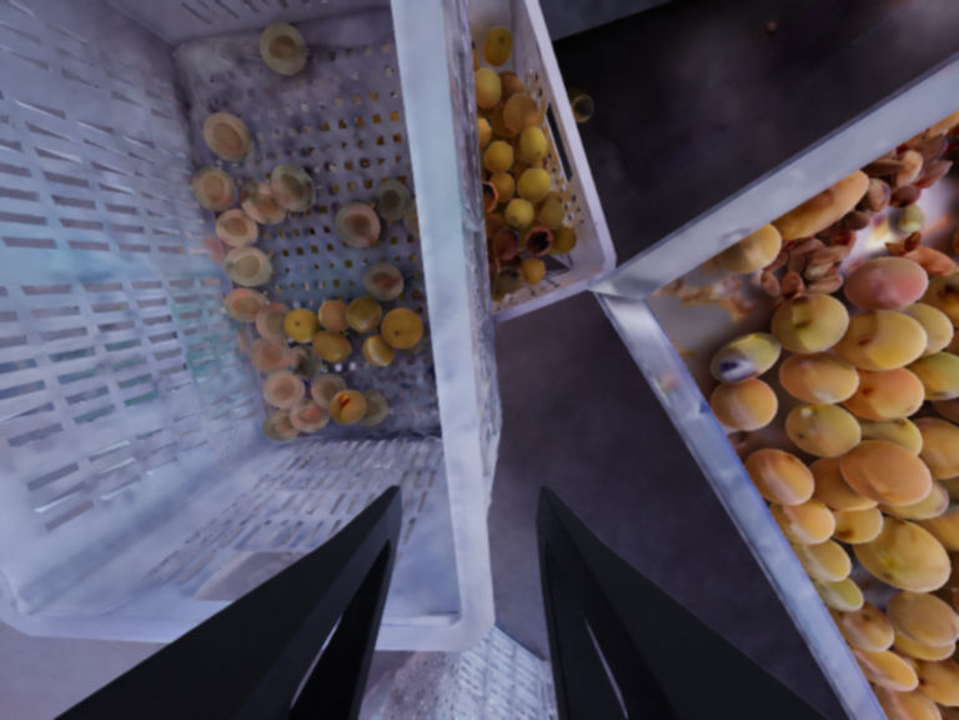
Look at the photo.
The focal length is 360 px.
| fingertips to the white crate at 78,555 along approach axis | 11.6 cm |
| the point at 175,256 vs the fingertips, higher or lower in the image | Higher |
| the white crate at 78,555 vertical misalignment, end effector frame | Down by 17.3 cm |
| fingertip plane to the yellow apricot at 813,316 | 16.0 cm |
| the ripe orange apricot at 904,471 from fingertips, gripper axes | Right by 29.0 cm, down by 7.9 cm and forward by 11.4 cm |
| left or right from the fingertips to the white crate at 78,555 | Left |
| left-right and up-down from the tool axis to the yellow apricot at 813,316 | Right by 23.4 cm and up by 1.7 cm |
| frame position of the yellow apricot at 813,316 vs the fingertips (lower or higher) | Higher |
